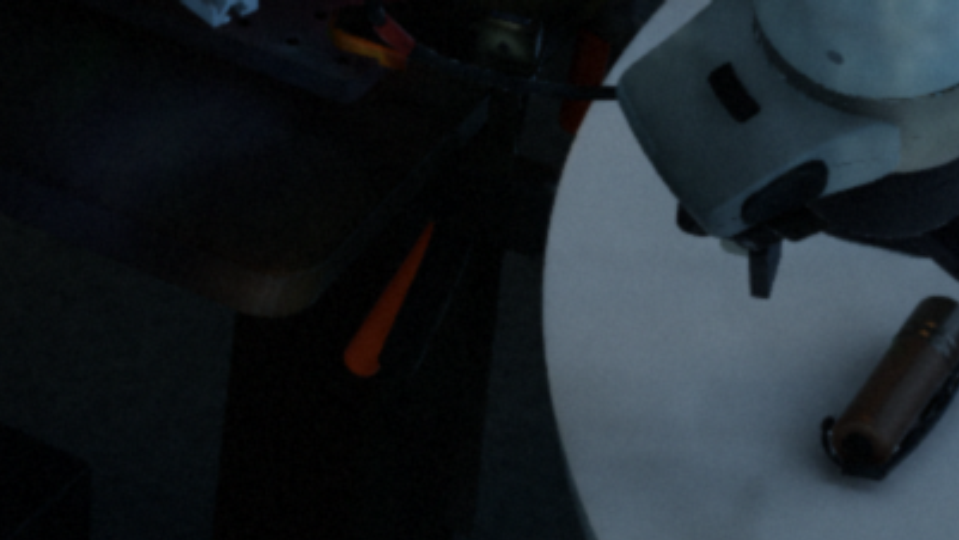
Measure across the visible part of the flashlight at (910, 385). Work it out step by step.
True size ≈ 3.3 cm
Edge pixels: (880, 360), (944, 412)
Size in pixels = sqrt((944 - 880)^2 + (412 - 360)^2) = 82 px
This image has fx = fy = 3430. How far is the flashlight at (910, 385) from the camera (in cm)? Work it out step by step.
Depth = focal length * true size / size in pixels = 3430 * 3.3 / 82 = 138.0 cm
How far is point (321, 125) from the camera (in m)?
1.471
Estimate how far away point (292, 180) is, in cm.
143.9
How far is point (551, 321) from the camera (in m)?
1.386
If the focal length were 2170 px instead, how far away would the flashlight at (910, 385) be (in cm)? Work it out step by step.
Depth = focal length * true size / size in pixels = 2170 * 3.3 / 82 = 87.3 cm
